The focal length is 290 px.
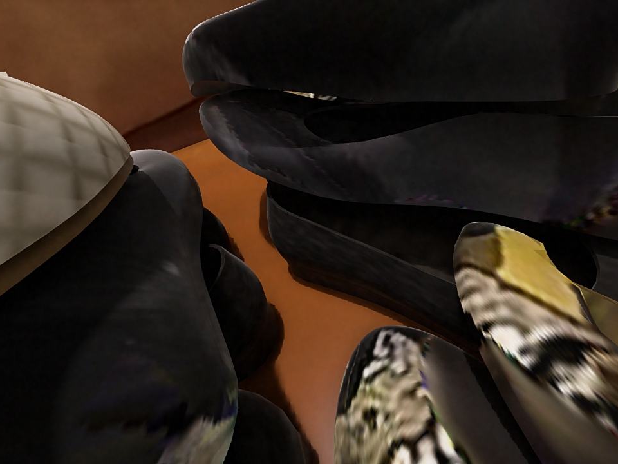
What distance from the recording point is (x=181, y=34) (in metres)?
0.35

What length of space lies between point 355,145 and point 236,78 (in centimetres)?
5.8

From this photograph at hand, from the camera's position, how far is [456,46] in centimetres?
8.3

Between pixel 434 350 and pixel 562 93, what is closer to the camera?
pixel 562 93

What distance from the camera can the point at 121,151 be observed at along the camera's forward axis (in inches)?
3.78

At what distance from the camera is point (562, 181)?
99 millimetres

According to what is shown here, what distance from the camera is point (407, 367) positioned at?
10.8 cm

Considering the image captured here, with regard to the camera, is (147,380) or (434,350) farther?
(434,350)

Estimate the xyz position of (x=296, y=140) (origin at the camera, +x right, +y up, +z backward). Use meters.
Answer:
(-0.004, 0.044, -0.140)

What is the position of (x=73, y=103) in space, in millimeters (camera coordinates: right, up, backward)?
(-64, 36, -90)

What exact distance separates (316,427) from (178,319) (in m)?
0.10

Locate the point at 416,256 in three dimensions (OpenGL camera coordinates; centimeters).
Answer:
(6.4, -1.4, -16.2)

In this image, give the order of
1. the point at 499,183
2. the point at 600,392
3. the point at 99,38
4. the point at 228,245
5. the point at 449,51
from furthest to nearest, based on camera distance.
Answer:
the point at 99,38
the point at 228,245
the point at 499,183
the point at 449,51
the point at 600,392

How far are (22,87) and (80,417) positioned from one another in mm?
69

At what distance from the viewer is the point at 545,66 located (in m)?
0.07

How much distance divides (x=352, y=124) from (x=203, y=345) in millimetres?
166

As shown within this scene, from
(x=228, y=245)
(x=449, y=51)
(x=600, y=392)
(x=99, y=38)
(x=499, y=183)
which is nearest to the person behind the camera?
(x=600, y=392)

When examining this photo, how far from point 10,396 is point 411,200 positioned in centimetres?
13.4

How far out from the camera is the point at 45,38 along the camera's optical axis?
1.047 feet

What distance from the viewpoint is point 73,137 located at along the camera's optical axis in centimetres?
7.2

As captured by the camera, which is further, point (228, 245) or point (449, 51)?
point (228, 245)

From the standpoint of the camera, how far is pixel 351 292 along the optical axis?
0.563ft

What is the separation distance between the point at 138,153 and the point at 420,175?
16.9cm
